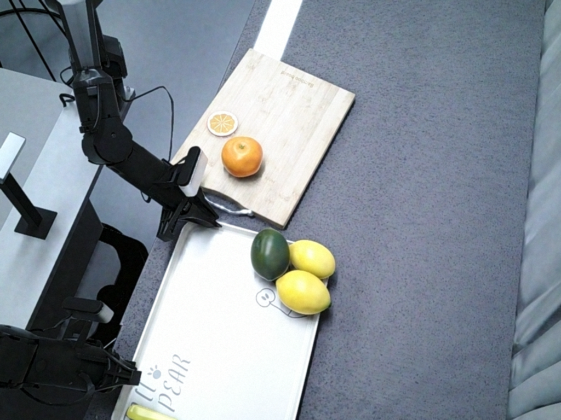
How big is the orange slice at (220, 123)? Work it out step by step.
Actual size ≈ 5.8 cm
Edges: (207, 125), (238, 121)
Apparent size = √((238 − 207)² + (125 − 121)²) = 31 px
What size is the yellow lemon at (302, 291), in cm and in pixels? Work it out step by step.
Actual size ≈ 7.4 cm
Edges: (292, 271), (313, 313)
Apparent size = √((313 − 292)² + (313 − 271)²) = 47 px
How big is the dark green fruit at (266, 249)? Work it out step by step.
Actual size ≈ 7.9 cm
Edges: (258, 232), (280, 276)
Apparent size = √((280 − 258)² + (276 − 232)²) = 49 px
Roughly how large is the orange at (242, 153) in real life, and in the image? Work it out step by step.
Actual size ≈ 7.1 cm
Edges: (242, 136), (242, 177)
Apparent size = 177 − 136 = 41 px
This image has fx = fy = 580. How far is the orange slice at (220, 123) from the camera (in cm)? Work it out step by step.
Depth = focal length × actual size / apparent size = 580 × 5.8 / 31 = 108.5 cm
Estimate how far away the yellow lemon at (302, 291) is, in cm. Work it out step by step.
Depth = focal length × actual size / apparent size = 580 × 7.4 / 47 = 91.3 cm
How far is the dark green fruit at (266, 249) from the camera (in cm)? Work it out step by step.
Depth = focal length × actual size / apparent size = 580 × 7.9 / 49 = 93.5 cm
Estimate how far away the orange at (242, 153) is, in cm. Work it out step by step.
Depth = focal length × actual size / apparent size = 580 × 7.1 / 41 = 100.4 cm
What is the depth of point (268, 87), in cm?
111.4
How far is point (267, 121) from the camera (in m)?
1.078
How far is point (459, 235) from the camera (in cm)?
102.3
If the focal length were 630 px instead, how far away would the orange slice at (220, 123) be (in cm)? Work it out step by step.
Depth = focal length × actual size / apparent size = 630 × 5.8 / 31 = 117.9 cm
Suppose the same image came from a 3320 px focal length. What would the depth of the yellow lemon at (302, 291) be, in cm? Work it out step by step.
Depth = focal length × actual size / apparent size = 3320 × 7.4 / 47 = 522.7 cm
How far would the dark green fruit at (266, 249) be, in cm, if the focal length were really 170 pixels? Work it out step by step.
Depth = focal length × actual size / apparent size = 170 × 7.9 / 49 = 27.4 cm
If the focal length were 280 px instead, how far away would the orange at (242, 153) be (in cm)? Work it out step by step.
Depth = focal length × actual size / apparent size = 280 × 7.1 / 41 = 48.5 cm
